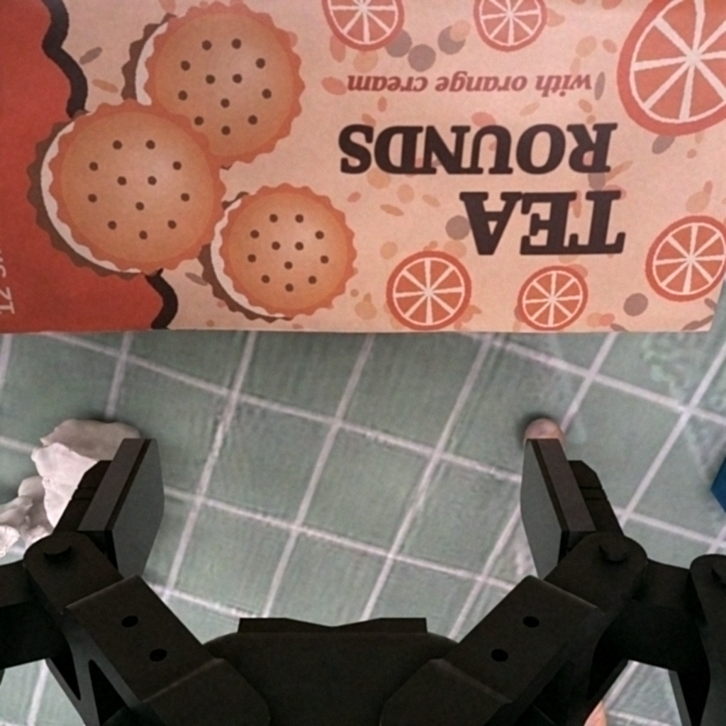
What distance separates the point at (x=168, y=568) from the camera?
around 325 mm
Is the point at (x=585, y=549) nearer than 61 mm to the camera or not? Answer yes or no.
no
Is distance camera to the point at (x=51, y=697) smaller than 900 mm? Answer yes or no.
yes
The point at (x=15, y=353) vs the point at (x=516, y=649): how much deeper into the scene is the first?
around 161 mm
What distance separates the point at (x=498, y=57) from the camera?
around 193 mm
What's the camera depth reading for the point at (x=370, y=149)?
around 202 mm
